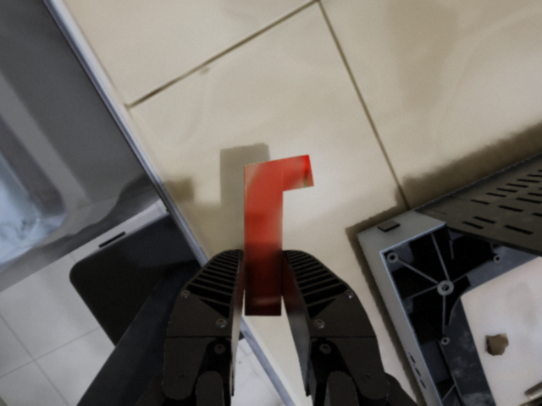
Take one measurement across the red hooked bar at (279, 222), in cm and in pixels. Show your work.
Physical size ~ 8.4 cm
Opposite edges: (279, 159), (279, 316)
Size in the image = 316 - 159 = 157 px
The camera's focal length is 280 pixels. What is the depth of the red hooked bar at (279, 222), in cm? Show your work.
Depth = focal length * physical size / size in the image = 280 * 8.4 / 157 = 15.0 cm
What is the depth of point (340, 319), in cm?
9.9
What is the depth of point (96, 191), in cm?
33.1
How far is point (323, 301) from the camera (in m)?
0.108
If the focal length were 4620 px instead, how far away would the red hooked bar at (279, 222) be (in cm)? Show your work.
Depth = focal length * physical size / size in the image = 4620 * 8.4 / 157 = 247.2 cm
